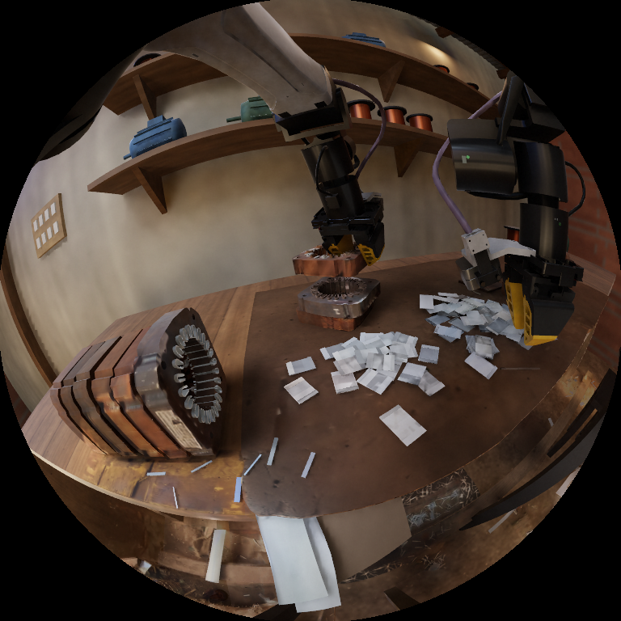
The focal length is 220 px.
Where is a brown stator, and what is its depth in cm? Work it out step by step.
Pixel: (304, 260)
Opposite edges: (292, 262), (364, 258)
Size in pixels = √((364 − 292)² + (262 − 258)²) = 72 px
Actual size ≈ 11.3 cm
Depth = focal length × actual size ÷ size in pixels = 220 × 11.3 ÷ 72 = 34.5 cm
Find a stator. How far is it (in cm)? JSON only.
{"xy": [354, 306], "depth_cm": 31.3}
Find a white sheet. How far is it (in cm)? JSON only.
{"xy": [301, 551], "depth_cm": 8.5}
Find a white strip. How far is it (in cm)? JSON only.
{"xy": [217, 535], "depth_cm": 42.3}
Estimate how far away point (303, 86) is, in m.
0.110
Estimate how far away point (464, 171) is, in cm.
12.5
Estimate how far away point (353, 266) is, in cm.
29.6
